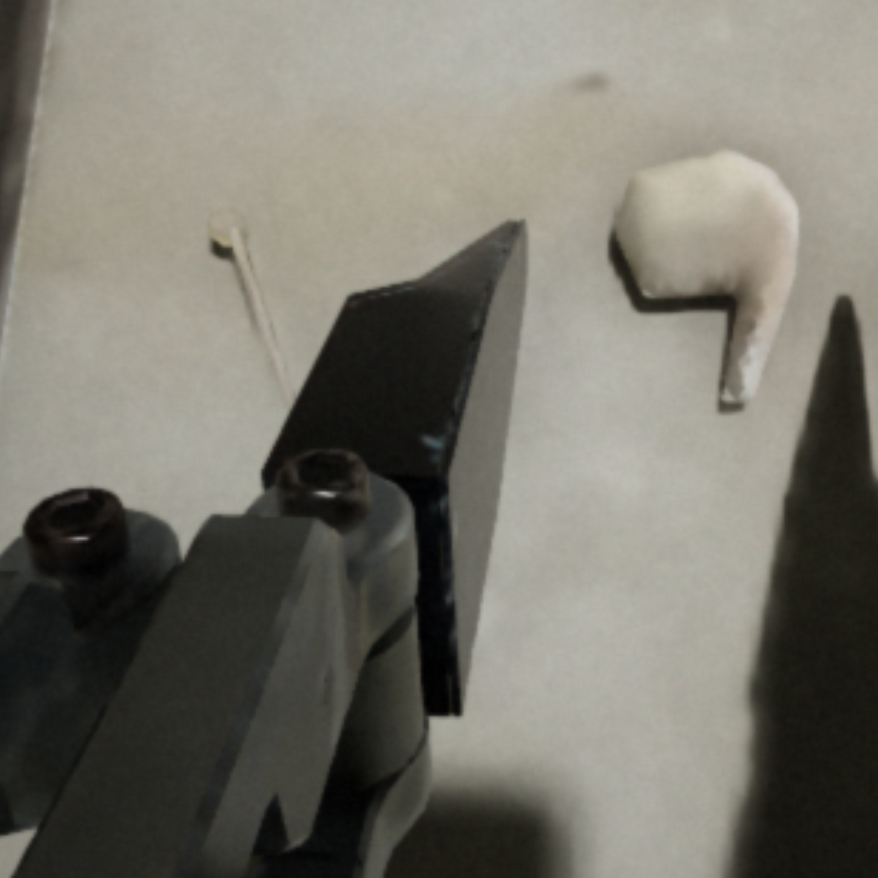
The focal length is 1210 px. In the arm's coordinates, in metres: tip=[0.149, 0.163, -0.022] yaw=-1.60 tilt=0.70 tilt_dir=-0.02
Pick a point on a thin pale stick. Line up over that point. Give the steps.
Thin pale stick: at (223, 225)
Going straight down, the gripper lands at: (703, 259)
Gap right in the picture ≈ -0.057 m
Gap up in the picture ≈ 0.004 m
Picture right, in the arm's axes = (cos(yaw), sin(yaw)) = (cos(-1.60), sin(-1.60)) = (-0.029, -1.000)
Picture up, in the arm's axes = (-sin(yaw), cos(yaw)) = (1.000, -0.029)
Move = gap right × picture right + gap up × picture up = -0.057 × (-0.029, -1.000) + 0.004 × (1.000, -0.029) = (0.006, 0.057) m
Goal = tip + move = (0.149, 0.163) + (0.006, 0.057) = (0.155, 0.220) m
Length of the move = √(0.006² + 0.057²) = 0.057 m
Lined up to begin with (within 0.02 m)? 0.057 ≥ 0.02, so no
